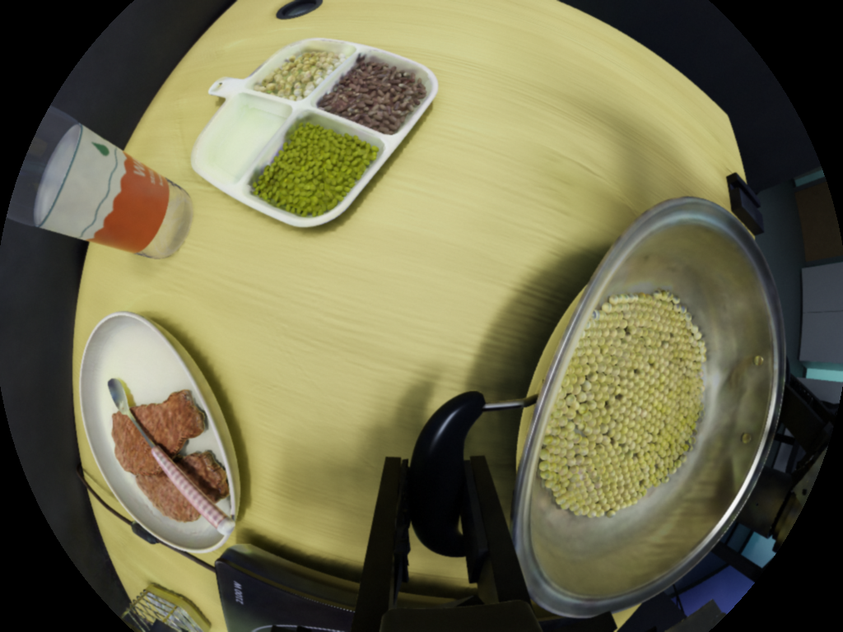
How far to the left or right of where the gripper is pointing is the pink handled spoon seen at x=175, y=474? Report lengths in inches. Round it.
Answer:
That's 7 inches to the left.
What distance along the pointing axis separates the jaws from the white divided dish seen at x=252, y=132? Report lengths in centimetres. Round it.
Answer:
That'd be 12 centimetres.
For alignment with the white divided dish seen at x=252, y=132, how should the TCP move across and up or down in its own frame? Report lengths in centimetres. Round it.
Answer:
You'd move 15 centimetres to the left and 20 centimetres up.
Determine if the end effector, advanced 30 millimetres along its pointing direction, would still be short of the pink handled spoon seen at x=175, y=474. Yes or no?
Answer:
No.
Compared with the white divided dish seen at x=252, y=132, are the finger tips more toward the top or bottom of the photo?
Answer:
The finger tips are closer to the bottom edge than the white divided dish seen at x=252, y=132.
